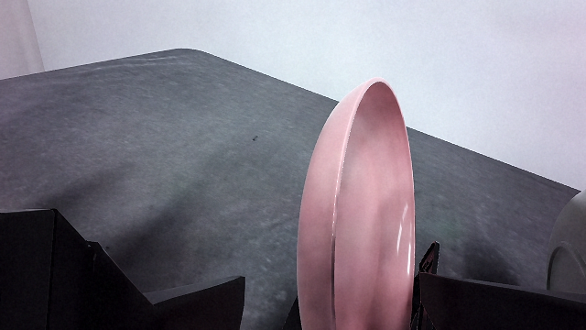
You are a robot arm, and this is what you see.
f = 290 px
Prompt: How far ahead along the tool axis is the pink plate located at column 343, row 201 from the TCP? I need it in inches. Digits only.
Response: 3.2

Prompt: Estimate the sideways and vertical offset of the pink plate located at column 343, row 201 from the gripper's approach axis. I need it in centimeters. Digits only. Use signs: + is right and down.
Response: (1.9, -2.6)

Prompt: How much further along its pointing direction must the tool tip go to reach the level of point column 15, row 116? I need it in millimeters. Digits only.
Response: 245

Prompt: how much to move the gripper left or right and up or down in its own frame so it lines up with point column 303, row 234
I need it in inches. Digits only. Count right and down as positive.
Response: (-0.3, -0.6)

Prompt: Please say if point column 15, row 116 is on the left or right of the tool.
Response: left

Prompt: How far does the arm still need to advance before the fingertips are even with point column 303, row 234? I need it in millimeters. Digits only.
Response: 17

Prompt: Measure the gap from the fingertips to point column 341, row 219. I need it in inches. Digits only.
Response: 3.2

